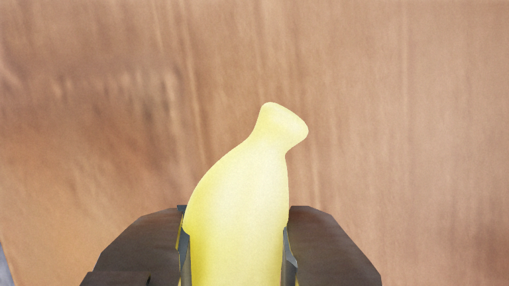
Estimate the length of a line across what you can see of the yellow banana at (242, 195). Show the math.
True size ~ 2.1 cm
Edges: (196, 187), (288, 204)
Apparent size = sqrt((288 - 196)**2 + (204 - 187)**2) = 94 px
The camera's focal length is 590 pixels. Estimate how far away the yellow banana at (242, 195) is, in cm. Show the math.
Depth = focal length * true size / apparent size = 590 * 2.1 / 94 = 13.2 cm
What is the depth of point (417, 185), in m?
0.18
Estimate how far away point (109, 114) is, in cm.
17.7
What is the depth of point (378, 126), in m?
0.17
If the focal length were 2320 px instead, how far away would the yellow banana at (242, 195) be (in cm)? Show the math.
Depth = focal length * true size / apparent size = 2320 * 2.1 / 94 = 51.8 cm
